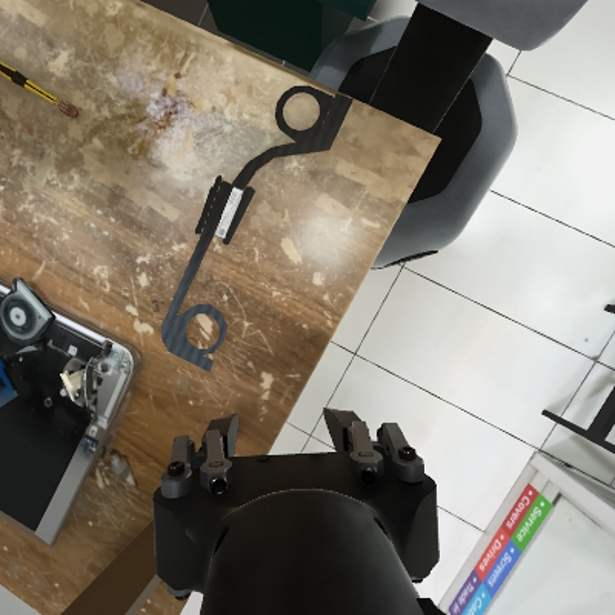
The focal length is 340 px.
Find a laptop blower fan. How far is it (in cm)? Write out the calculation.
Pixel: (20, 305)
Edges: (3, 296), (42, 336)
Apparent size = √((42 − 3)² + (336 − 296)²) = 56 px
True size ≈ 5.4 cm
Depth = focal length × true size ÷ apparent size = 340 × 5.4 ÷ 56 = 32.8 cm
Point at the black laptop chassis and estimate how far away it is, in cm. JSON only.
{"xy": [53, 431], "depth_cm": 33.7}
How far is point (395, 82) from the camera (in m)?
0.582
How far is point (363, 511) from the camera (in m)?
0.084
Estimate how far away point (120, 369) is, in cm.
32.3
